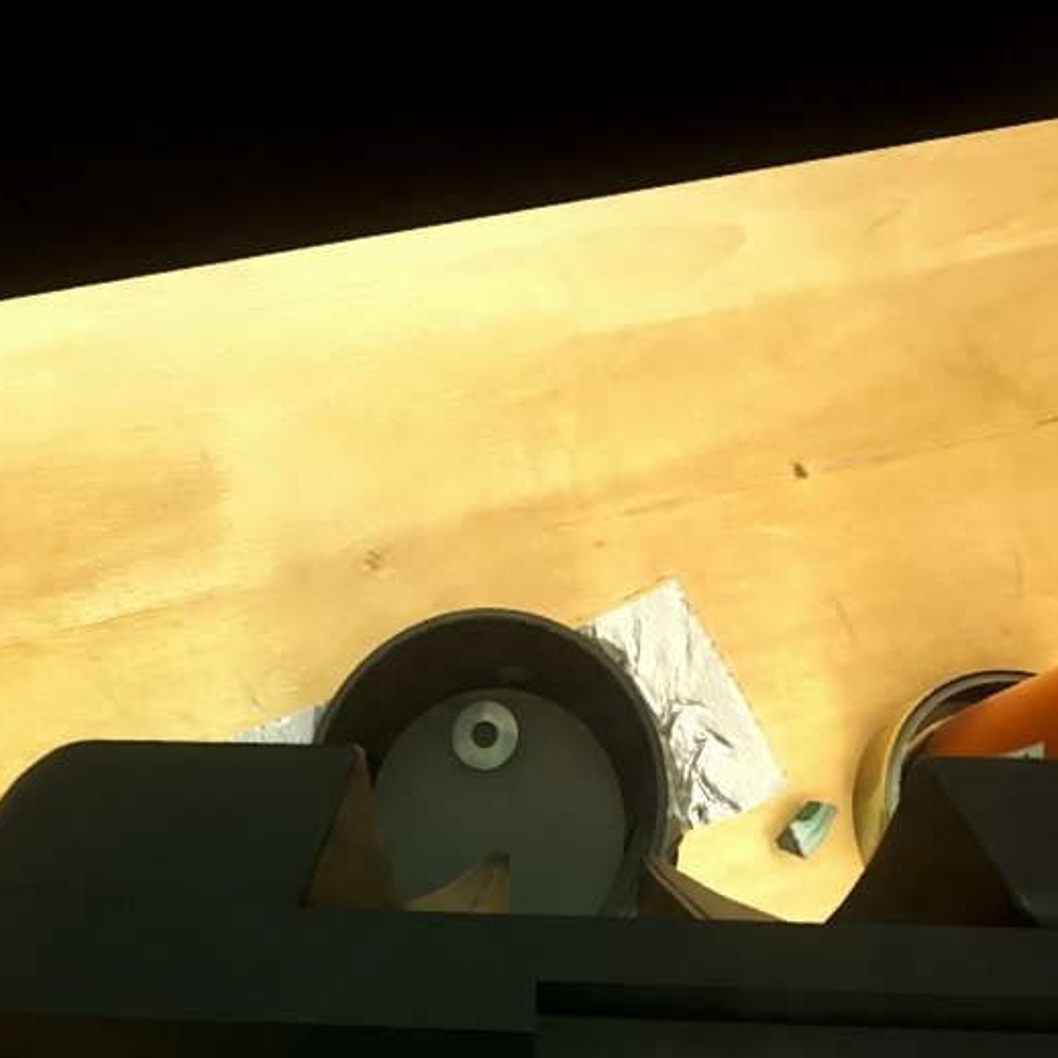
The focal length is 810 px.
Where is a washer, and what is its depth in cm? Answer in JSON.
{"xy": [461, 732], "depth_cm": 23.8}
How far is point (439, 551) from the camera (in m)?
0.274
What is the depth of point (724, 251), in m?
0.340
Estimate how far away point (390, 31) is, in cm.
58.4
